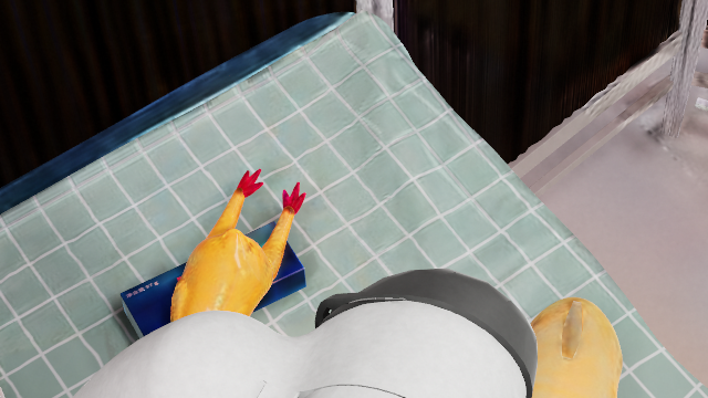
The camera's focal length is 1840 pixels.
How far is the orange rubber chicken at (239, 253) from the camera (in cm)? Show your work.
Physical size ≈ 7.4 cm
Opposite edges: (205, 238), (277, 271)
Apparent size = √((277 − 205)² + (271 − 238)²) = 79 px
Distance = focal length × physical size / apparent size = 1840 × 7.4 / 79 = 172.4 cm
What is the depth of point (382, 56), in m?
1.889
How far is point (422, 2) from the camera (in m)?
2.004
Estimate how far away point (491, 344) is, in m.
0.934
